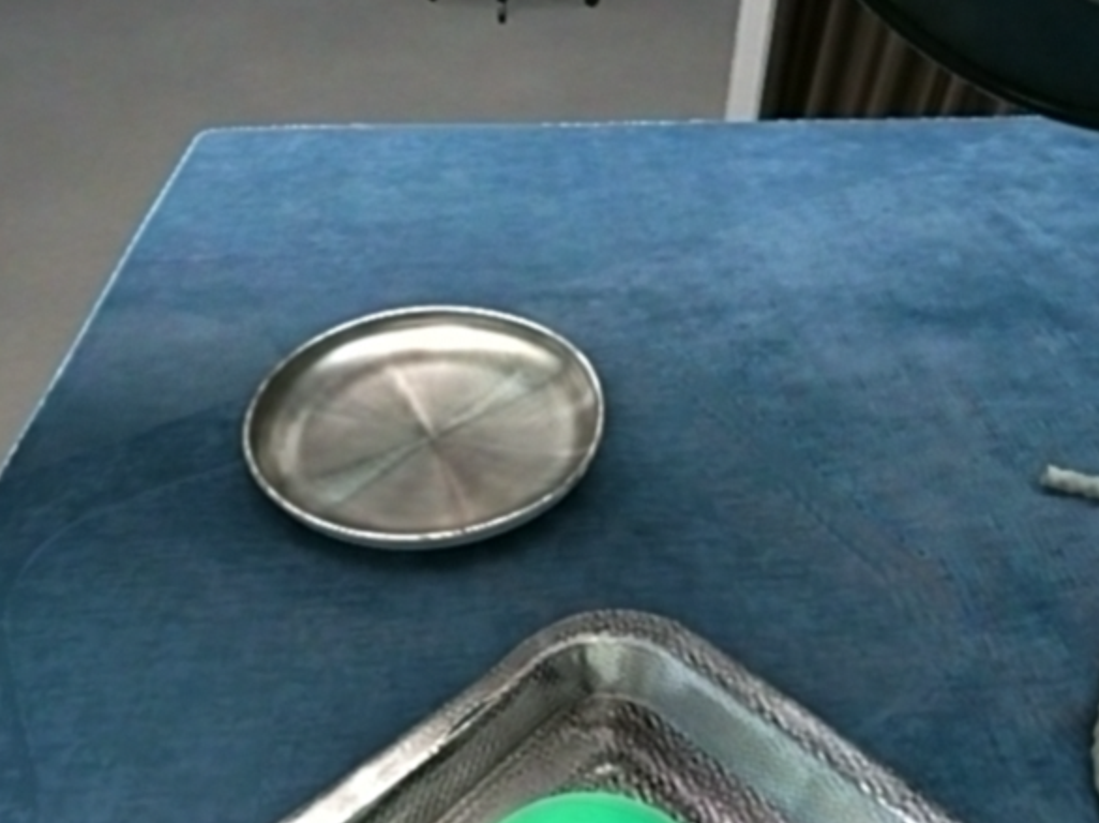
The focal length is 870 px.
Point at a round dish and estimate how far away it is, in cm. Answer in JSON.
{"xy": [407, 430], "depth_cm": 34.5}
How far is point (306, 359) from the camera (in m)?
0.362
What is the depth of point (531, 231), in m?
0.460
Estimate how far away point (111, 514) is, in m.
0.313
